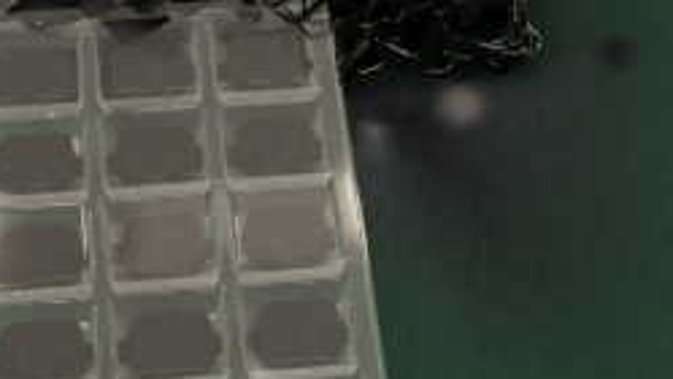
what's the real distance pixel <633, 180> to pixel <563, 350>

approx. 11.4 centimeters

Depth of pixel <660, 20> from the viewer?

approx. 112.9 centimeters

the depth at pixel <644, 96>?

approx. 109.6 centimeters

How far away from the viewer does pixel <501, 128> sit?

approx. 107.8 centimeters

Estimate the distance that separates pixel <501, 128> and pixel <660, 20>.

approx. 12.2 centimeters

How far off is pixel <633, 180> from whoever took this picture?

approx. 106.1 centimeters

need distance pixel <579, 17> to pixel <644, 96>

approx. 6.3 centimeters

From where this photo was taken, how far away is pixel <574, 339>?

approx. 100.0 centimeters

